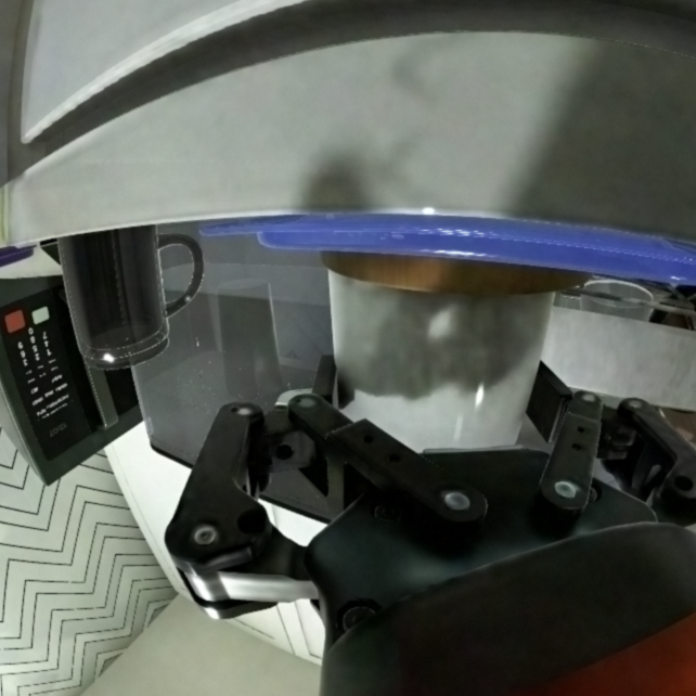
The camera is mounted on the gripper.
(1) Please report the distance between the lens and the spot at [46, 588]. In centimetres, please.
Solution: 65.6
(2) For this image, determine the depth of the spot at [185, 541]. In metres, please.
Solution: 0.063
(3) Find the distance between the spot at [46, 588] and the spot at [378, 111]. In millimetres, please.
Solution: 1254
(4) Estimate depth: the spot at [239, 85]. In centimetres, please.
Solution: 6.7
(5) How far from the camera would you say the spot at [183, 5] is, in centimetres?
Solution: 7.0
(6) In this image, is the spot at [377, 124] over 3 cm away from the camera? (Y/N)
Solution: Y
